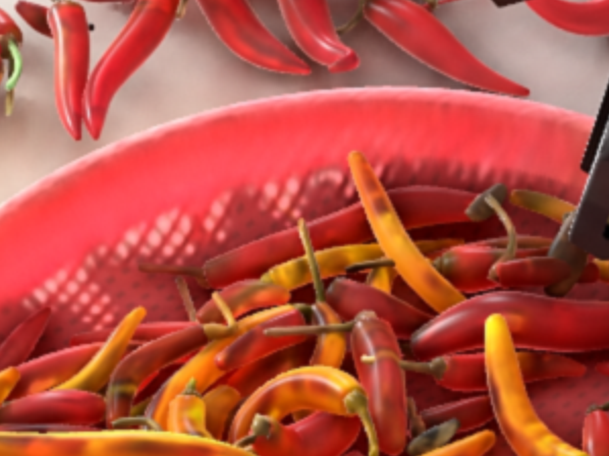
Input: depth of the yellow chili @ (524,440)
Answer in cm. Just the number.
Output: 111.2
Input: depth of pixel (102,355)
Answer in cm. Just the number.
Output: 114.6
Input: depth of pixel (76,196)
Answer in cm. Just the number.
Output: 118.3
Input: depth of pixel (440,308)
Answer in cm. Just the number.
Output: 116.0
Input: depth of pixel (98,320)
Answer in cm. Just the number.
Output: 118.4
Input: depth of pixel (198,237)
Answer in cm. Just the number.
Output: 120.2
Input: Tell me the distance from the viewpoint to pixel (516,151). Answer in cm. Just the number.
Output: 118.8
